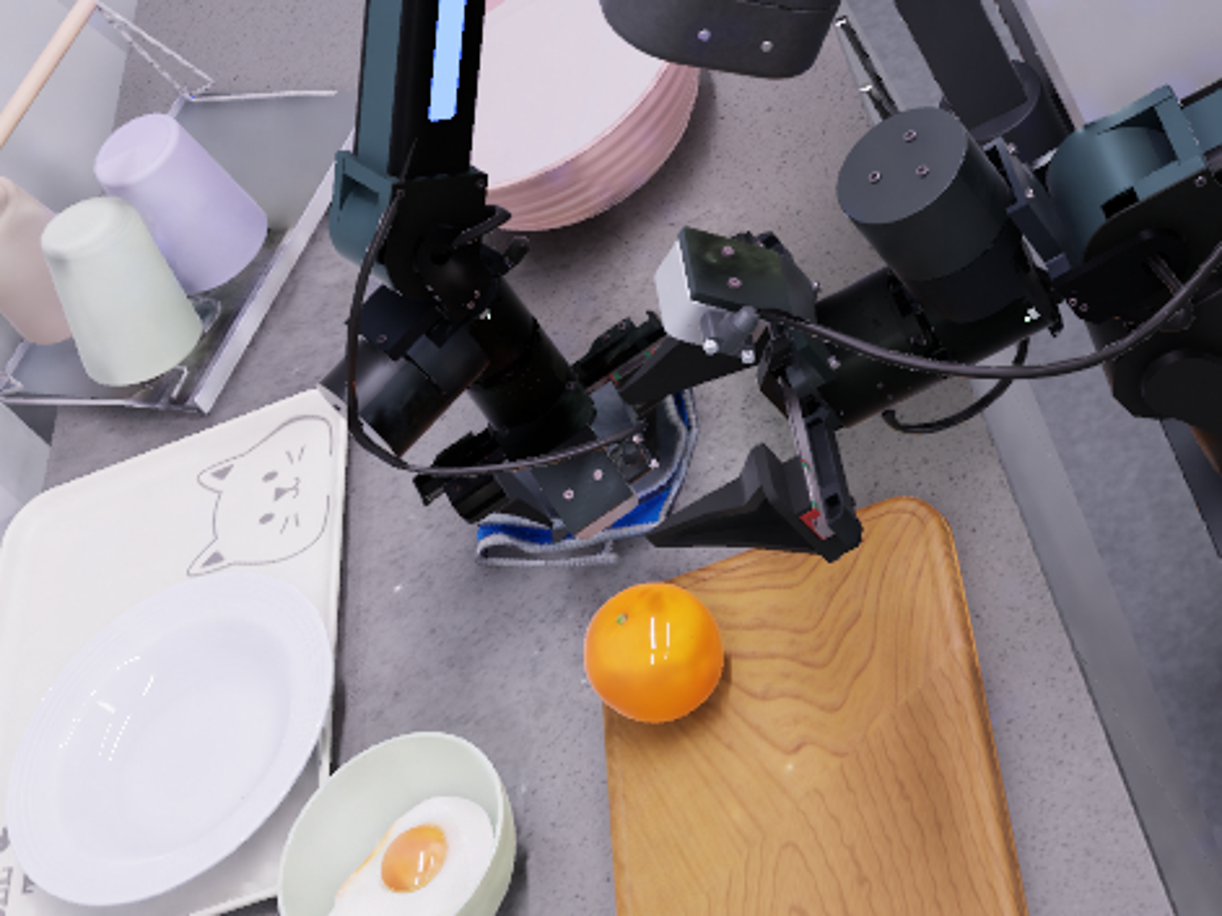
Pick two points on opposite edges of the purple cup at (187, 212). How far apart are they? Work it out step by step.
Actual size ≈ 12.8 cm
Edge pixels: (112, 134), (241, 269)
Size in the image = √((241 - 112)² + (269 - 134)²) = 187 px
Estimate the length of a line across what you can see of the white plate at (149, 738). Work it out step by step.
Actual size ≈ 22.5 cm
Edge pixels: (28, 879), (308, 599)
Size in the image = √((308 - 28)² + (879 - 599)²) = 396 px
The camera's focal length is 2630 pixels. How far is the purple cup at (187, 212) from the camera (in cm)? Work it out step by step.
Distance from the camera = focal length × actual size / size in the image = 2630 × 12.8 / 187 = 180.0 cm
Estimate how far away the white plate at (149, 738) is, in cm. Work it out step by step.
Distance from the camera = focal length × actual size / size in the image = 2630 × 22.5 / 396 = 149.4 cm
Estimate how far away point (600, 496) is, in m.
1.469
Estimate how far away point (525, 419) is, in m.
1.501
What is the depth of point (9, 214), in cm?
182.1
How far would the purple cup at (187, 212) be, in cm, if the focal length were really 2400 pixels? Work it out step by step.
Distance from the camera = focal length × actual size / size in the image = 2400 × 12.8 / 187 = 164.3 cm
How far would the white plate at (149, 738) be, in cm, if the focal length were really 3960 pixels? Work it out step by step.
Distance from the camera = focal length × actual size / size in the image = 3960 × 22.5 / 396 = 225.0 cm
